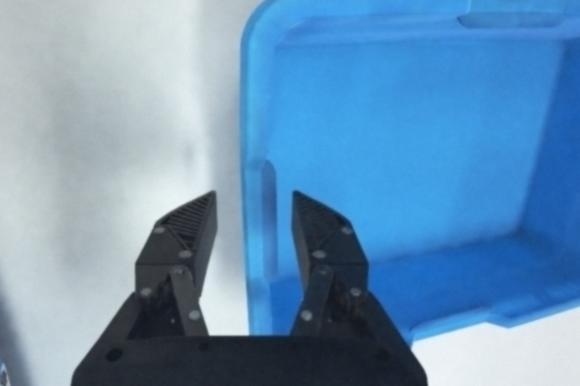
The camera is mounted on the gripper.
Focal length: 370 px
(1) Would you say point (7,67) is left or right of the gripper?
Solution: left
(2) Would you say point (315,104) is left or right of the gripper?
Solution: right
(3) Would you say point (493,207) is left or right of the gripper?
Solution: right
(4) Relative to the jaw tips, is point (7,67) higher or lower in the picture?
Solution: Higher
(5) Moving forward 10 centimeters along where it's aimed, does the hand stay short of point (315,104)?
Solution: No
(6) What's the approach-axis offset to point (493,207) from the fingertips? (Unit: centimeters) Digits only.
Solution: 11.5
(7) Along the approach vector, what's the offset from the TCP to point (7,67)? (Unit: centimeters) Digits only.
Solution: 1.4
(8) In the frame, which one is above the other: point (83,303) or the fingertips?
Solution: The fingertips
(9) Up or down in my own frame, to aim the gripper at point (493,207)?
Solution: down
